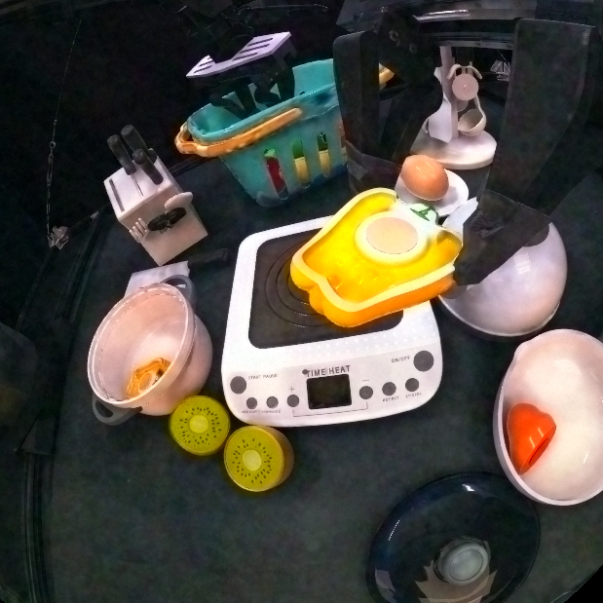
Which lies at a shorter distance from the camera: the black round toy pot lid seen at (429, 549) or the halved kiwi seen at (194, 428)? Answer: The black round toy pot lid
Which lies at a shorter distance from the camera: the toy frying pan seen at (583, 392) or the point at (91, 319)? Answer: The toy frying pan seen at (583, 392)
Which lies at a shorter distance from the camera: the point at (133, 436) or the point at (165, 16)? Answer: The point at (133, 436)
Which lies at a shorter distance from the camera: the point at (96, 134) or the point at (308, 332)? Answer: The point at (308, 332)
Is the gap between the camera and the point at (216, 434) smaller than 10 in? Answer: Yes
